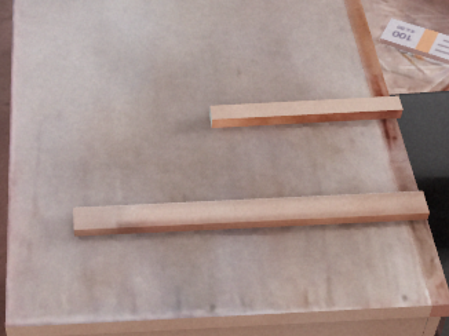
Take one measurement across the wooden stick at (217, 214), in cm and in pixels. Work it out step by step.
Actual size ≈ 32.3 cm
Edge pixels: (73, 221), (426, 205)
Apparent size = √((426 − 73)² + (221 − 205)²) = 353 px
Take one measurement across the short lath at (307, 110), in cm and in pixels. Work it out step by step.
Actual size ≈ 19.0 cm
Edge pixels: (209, 116), (401, 106)
Apparent size = √((401 − 209)² + (116 − 106)²) = 192 px
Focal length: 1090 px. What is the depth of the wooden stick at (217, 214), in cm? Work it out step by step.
Distance = focal length × actual size / apparent size = 1090 × 32.3 / 353 = 99.7 cm
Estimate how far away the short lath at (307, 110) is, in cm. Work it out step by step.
Distance = focal length × actual size / apparent size = 1090 × 19.0 / 192 = 107.9 cm
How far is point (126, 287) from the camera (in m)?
0.954
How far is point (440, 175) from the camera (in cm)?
182.6
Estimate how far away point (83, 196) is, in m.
1.023
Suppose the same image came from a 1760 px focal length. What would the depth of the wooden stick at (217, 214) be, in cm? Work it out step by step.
Distance = focal length × actual size / apparent size = 1760 × 32.3 / 353 = 161.0 cm
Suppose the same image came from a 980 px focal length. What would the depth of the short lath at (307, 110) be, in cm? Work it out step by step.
Distance = focal length × actual size / apparent size = 980 × 19.0 / 192 = 97.0 cm
